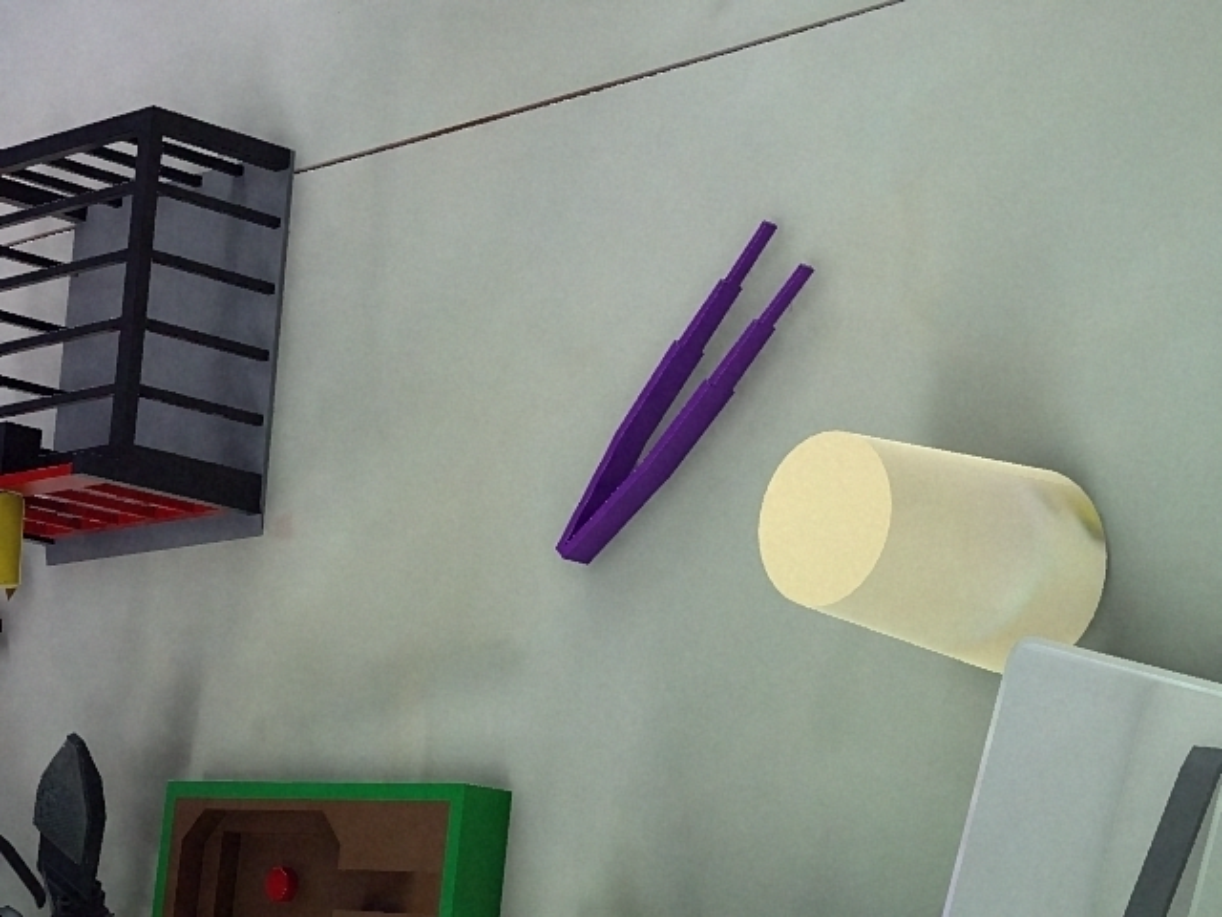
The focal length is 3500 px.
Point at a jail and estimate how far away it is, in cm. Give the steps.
Pixel: (203, 396)
Edges: (147, 106), (147, 552)
Size in pixels = 552 - 106 = 446 px
Actual size ≈ 17.8 cm
Depth = focal length · actual size / size in pixels = 3500 · 17.8 / 446 = 139.7 cm
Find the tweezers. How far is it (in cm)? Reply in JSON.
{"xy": [604, 493], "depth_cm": 116.7}
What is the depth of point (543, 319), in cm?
121.7
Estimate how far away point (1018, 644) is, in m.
0.955
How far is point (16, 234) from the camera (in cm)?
146.8
